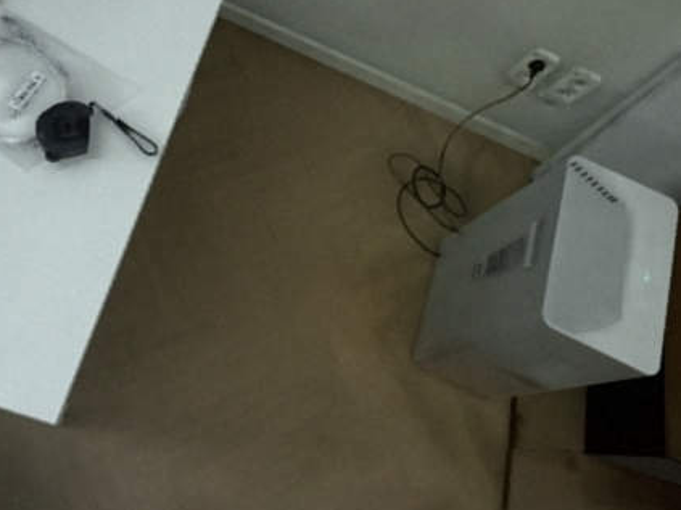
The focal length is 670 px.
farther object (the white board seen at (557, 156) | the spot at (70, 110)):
the white board seen at (557, 156)
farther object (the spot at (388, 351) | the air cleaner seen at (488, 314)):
the spot at (388, 351)
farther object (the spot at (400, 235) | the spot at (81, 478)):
the spot at (400, 235)
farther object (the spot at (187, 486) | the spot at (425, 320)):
the spot at (425, 320)
